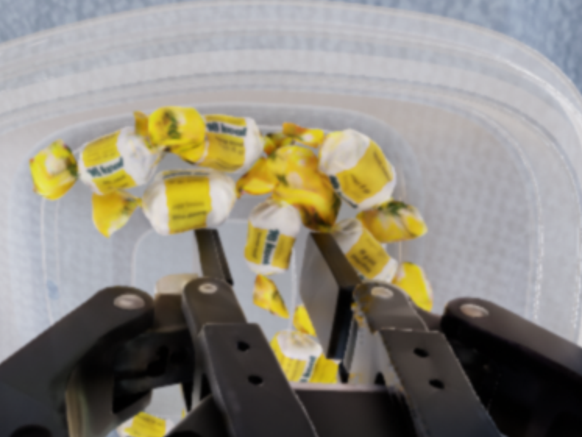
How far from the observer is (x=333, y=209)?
177 mm

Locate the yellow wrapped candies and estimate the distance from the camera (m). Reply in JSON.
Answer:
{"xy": [379, 214], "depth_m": 0.180}

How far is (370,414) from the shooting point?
0.315 feet

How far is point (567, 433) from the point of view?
0.115 m

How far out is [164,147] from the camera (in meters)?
0.149

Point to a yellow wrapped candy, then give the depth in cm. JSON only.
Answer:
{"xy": [267, 247], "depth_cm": 16.9}

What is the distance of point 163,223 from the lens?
158mm

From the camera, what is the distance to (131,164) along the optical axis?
0.480 ft

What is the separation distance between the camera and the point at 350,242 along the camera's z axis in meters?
0.173

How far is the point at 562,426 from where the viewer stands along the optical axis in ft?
0.379
